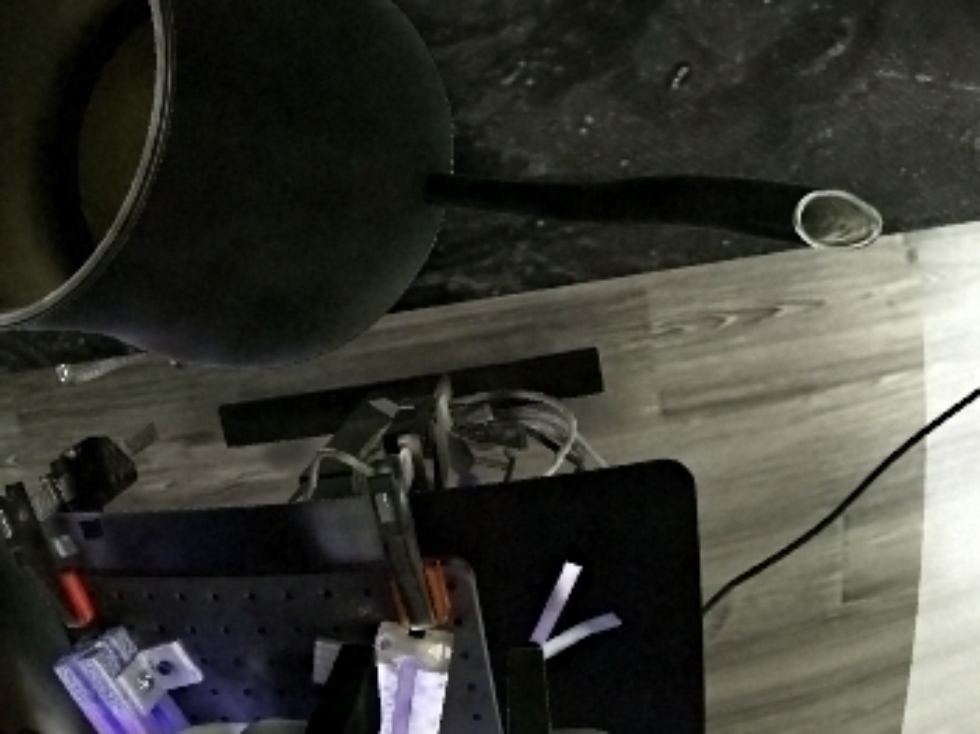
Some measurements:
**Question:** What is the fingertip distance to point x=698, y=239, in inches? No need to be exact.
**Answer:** Around 7 inches

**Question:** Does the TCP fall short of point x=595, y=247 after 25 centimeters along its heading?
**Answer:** Nope

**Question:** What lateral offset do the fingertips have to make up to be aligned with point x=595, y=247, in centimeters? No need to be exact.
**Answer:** Right by 5 centimeters

